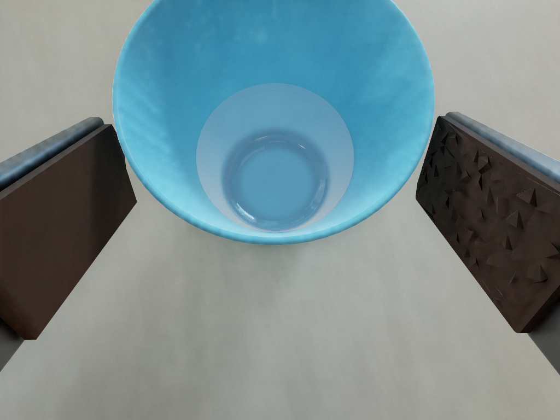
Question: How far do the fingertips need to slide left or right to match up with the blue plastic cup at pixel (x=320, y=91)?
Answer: 17 millimeters right

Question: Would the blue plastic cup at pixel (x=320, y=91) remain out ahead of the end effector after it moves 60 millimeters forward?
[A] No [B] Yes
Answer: A

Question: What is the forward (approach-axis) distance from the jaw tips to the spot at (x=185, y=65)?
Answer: 22 millimeters

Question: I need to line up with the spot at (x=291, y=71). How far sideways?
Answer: 6 millimeters right

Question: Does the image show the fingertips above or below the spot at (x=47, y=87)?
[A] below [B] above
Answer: A

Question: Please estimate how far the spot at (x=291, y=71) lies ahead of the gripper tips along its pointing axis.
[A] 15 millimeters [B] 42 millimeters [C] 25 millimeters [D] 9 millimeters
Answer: B

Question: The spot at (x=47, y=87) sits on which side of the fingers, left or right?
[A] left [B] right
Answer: A

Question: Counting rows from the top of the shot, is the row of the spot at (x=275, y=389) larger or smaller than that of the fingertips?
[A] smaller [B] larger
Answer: B

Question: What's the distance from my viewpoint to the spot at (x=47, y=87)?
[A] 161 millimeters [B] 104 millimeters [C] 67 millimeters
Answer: A

